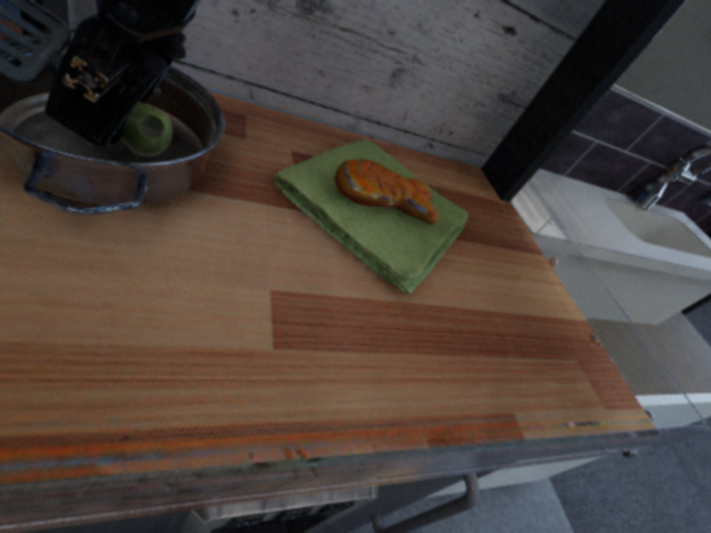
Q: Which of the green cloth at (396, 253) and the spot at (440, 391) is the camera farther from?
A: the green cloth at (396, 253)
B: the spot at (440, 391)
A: A
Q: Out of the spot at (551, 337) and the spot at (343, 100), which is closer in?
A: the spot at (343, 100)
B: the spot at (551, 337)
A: B
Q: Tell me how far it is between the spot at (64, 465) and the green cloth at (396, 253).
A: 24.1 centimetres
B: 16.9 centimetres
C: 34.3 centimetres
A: B
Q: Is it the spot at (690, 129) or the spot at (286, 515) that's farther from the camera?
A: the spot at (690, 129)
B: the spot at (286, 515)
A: A
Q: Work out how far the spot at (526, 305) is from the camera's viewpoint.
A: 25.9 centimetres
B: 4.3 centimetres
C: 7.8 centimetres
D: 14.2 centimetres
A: A
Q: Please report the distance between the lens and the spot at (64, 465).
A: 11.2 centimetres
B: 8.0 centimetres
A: A
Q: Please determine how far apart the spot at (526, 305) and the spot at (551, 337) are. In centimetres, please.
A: 2.5 centimetres
